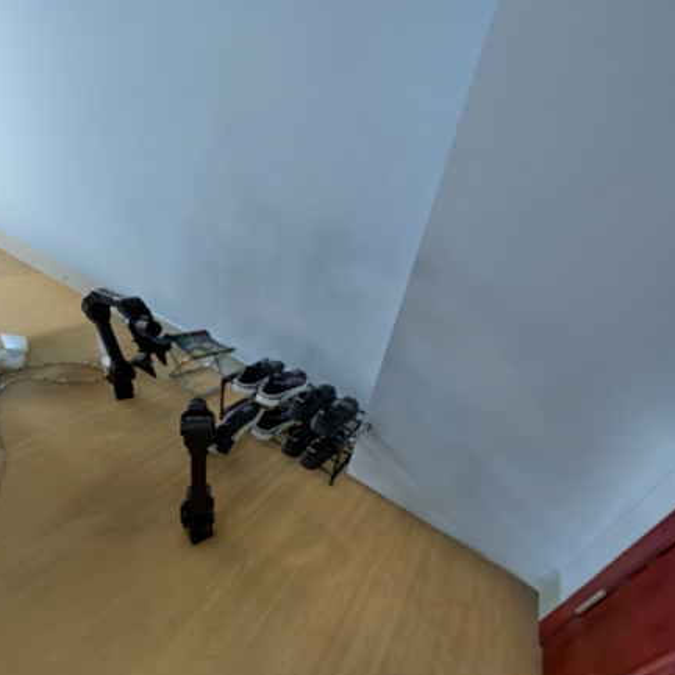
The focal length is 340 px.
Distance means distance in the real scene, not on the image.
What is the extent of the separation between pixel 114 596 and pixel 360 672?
2.133 feet

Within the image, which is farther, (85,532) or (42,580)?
(85,532)

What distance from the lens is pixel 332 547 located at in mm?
998

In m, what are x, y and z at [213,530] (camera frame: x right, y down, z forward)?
(-0.383, 0.629, 0.984)

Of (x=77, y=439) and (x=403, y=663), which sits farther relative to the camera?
(x=77, y=439)

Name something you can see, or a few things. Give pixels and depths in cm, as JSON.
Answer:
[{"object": "folding stool", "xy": [186, 342], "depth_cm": 157.9}]

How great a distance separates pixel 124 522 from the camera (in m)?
0.959

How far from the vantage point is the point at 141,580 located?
2.689 feet

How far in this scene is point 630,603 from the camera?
0.628m

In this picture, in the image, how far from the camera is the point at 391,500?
122.4 centimetres

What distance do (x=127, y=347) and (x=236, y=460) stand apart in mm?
948

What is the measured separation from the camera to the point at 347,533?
3.464 ft

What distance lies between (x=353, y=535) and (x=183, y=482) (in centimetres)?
61.7

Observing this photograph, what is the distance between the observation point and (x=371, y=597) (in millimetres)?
871

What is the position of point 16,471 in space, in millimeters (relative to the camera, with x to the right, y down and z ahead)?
(-991, 449, 1055)

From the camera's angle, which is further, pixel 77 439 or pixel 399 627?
pixel 77 439

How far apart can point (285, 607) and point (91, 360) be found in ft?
4.676

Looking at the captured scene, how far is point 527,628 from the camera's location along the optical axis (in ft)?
2.814
